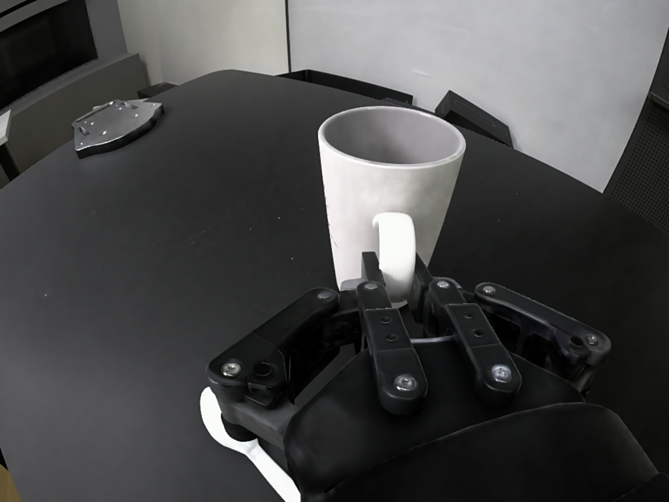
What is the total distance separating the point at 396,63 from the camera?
880 mm

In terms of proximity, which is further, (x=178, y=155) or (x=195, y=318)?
(x=178, y=155)

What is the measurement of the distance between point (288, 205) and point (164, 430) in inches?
9.38

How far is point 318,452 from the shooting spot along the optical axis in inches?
2.36

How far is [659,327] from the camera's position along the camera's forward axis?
21.5cm

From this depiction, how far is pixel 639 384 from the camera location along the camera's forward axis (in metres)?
0.180

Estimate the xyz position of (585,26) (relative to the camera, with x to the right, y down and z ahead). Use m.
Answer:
(0.580, -0.518, 0.465)

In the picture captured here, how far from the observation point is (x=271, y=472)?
6.35 inches

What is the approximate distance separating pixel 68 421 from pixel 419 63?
3.470ft

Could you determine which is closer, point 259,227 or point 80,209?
point 259,227

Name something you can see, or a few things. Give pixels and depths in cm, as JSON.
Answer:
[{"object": "metal mounting plate", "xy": [113, 129], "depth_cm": 46.0}, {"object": "white mug", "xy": [402, 156], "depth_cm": 22.4}]

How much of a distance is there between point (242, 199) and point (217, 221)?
4.1cm

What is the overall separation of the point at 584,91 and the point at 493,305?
2.692 ft

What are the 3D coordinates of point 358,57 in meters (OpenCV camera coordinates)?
(0.081, -0.641, 0.949)

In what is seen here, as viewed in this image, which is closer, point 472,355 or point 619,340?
point 472,355

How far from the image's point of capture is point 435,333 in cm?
12.8

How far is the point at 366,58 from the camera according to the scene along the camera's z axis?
0.934 m

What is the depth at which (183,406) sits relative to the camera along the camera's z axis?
19.0cm
